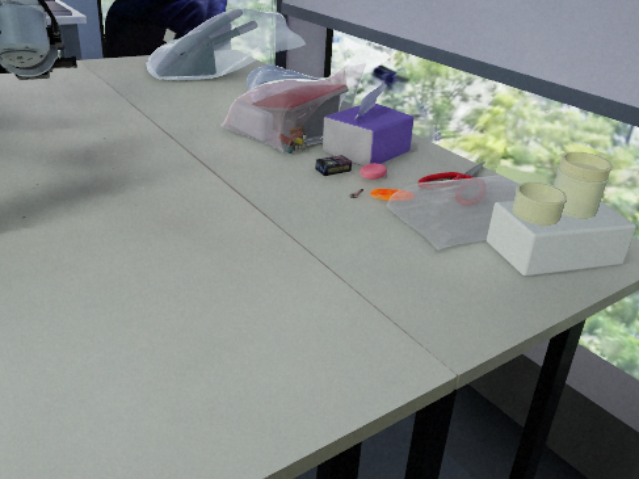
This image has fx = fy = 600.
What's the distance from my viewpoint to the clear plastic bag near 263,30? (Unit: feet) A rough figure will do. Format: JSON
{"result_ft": 4}
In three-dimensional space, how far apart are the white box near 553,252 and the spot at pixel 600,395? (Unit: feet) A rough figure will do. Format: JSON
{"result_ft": 3}
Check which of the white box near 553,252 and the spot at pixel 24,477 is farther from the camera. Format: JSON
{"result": "white box near 553,252"}
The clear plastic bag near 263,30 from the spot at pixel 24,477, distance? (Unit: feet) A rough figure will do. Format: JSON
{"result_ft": 4}
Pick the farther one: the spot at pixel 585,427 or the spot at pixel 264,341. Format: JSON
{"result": "spot at pixel 585,427"}
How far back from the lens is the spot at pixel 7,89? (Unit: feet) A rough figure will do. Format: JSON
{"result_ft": 4}
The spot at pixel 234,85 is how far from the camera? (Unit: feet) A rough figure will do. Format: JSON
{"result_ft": 4}
